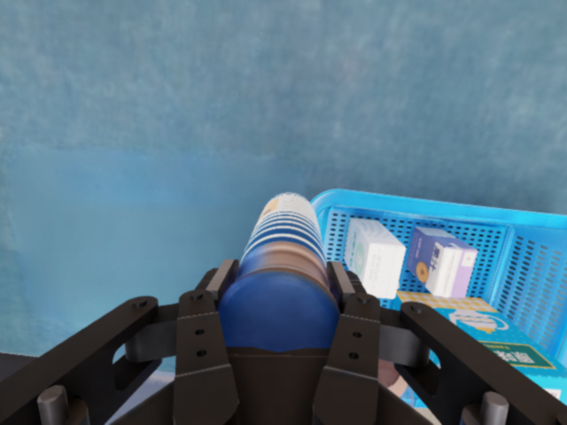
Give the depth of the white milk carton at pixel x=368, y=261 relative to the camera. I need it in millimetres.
328 mm

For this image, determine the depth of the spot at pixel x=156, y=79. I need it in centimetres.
39.0 cm

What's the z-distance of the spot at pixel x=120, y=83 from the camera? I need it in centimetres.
39.2 cm

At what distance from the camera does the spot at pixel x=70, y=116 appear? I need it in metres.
0.403 m

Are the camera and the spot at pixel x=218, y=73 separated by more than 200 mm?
Yes

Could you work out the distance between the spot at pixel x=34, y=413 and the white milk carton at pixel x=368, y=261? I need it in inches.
11.8 in

